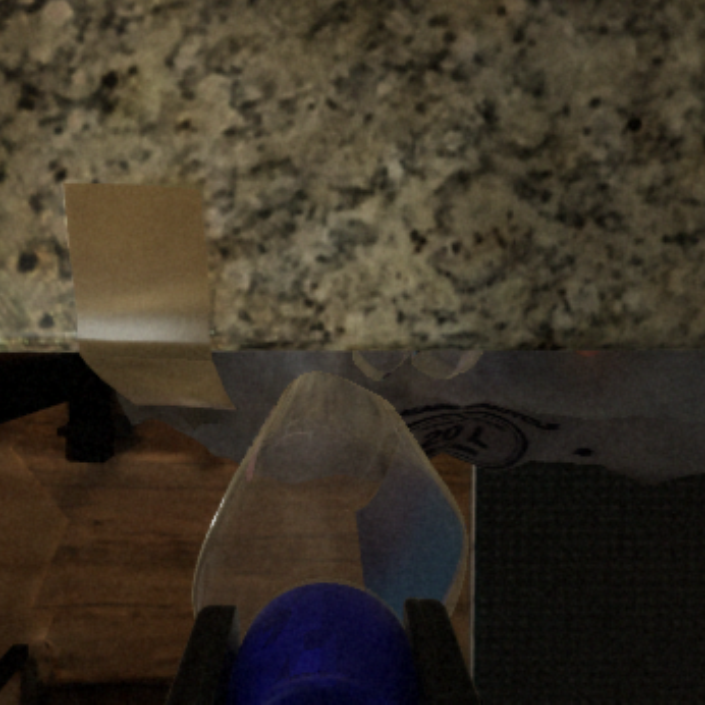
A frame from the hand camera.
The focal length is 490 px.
How far must the end effector move forward until its tips are level with the bottle at pixel (365, 483)?
=> 19 mm.
Need to align with the bottle at pixel (365, 483): what's my horizontal and vertical correction?
=> 9 mm to the right, 26 mm up.
